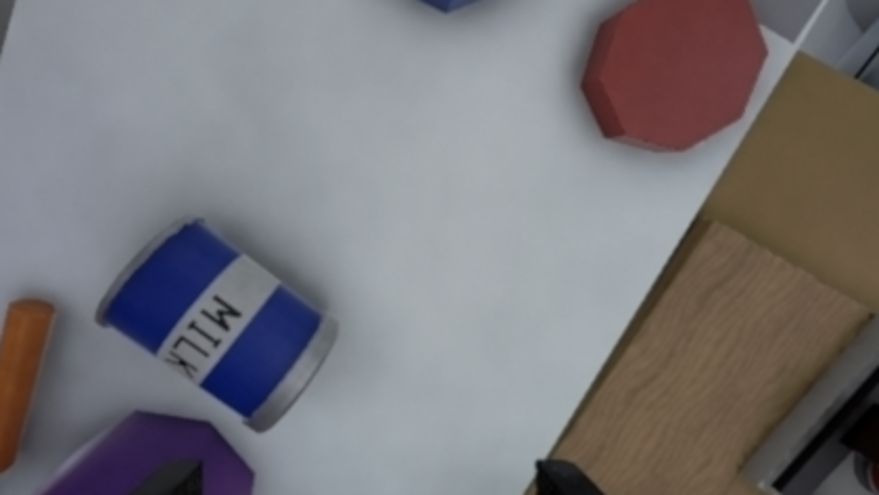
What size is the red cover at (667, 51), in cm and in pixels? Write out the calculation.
Actual span ≈ 5.9 cm
Endpoints: (638, 0), (714, 133)
Span in the image = sqrt((714 - 638)^2 + (133 - 0)^2) = 153 px
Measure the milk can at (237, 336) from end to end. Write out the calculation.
Actual span ≈ 7.2 cm
Endpoints: (133, 258), (306, 388)
Span in the image = sqrt((306 - 133)^2 + (388 - 258)^2) = 216 px
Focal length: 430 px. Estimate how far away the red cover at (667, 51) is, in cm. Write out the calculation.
Depth = focal length * actual span / span in the image = 430 * 5.9 / 153 = 16.6 cm
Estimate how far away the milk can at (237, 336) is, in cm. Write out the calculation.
Depth = focal length * actual span / span in the image = 430 * 7.2 / 216 = 14.3 cm
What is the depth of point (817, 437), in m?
0.227
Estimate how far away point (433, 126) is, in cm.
18.2
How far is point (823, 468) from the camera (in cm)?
22.2
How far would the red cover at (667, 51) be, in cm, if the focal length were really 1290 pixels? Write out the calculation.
Depth = focal length * actual span / span in the image = 1290 * 5.9 / 153 = 49.7 cm
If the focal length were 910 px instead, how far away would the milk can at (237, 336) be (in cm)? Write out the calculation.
Depth = focal length * actual span / span in the image = 910 * 7.2 / 216 = 30.3 cm
